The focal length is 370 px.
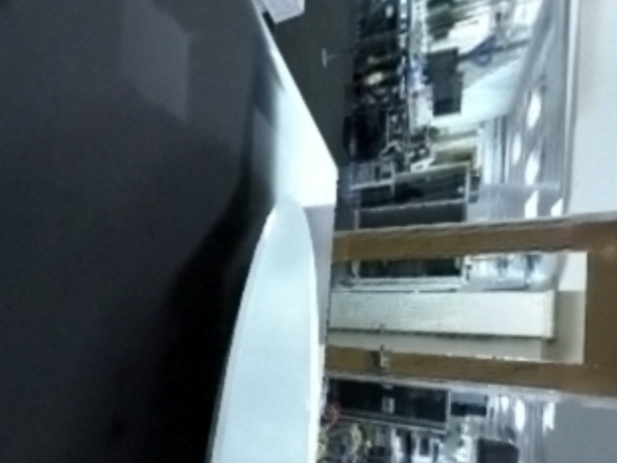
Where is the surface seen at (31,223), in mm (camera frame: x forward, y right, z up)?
(74, -62, 1)

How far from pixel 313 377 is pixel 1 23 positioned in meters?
0.243

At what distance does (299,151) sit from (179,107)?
4.85 inches

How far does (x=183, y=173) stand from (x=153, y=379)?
71 mm

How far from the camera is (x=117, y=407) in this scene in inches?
3.44

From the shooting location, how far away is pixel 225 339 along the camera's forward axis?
0.484 feet

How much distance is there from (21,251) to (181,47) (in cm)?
9.3

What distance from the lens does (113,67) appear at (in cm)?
10.6

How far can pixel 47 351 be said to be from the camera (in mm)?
71

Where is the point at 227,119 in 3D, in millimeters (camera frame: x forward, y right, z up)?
(165, -38, 41)

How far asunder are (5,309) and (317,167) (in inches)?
9.37

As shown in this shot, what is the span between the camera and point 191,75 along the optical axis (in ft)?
0.468

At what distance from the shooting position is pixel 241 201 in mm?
172

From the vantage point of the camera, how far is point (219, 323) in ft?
0.473

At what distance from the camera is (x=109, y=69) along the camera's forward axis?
104mm

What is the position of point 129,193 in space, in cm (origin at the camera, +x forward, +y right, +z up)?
(10.5, -5.4, 0.9)

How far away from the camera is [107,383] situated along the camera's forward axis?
86 mm
